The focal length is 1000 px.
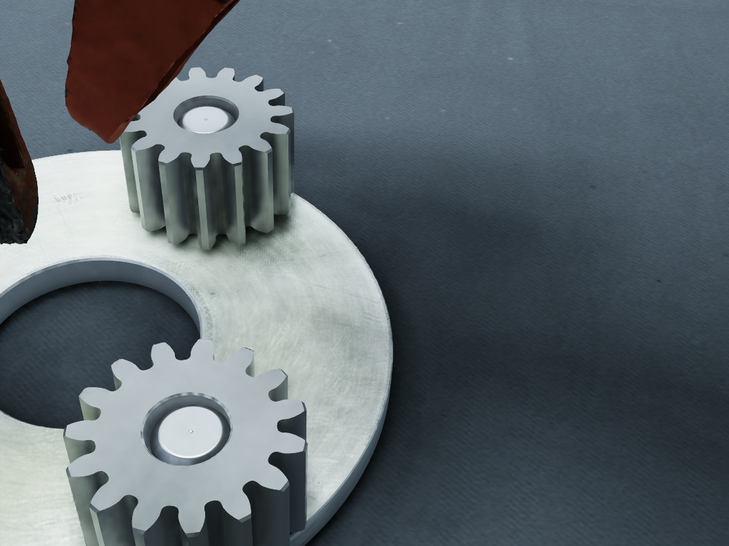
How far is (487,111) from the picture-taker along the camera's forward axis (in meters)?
0.307

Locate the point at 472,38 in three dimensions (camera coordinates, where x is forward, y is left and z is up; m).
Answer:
(0.337, -0.036, 0.079)

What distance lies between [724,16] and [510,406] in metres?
0.201

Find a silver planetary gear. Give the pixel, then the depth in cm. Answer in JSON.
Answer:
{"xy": [219, 525], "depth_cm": 16.9}

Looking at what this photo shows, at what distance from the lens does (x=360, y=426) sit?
0.685ft

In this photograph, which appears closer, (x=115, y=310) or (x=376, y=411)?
(x=376, y=411)

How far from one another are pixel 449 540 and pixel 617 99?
16.9 cm

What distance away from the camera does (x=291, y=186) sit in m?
0.258

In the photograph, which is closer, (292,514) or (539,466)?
(292,514)

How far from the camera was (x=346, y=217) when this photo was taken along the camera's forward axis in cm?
26.8

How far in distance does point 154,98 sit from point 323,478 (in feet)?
0.269

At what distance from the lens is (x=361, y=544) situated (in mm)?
198

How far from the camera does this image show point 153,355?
0.607ft

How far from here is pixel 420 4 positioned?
1.155 ft

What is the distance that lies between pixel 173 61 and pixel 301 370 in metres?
0.077

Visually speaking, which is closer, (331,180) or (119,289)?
(119,289)

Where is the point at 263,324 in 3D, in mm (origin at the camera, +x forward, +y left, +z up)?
(228, 23, -12)

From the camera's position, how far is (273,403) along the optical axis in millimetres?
178
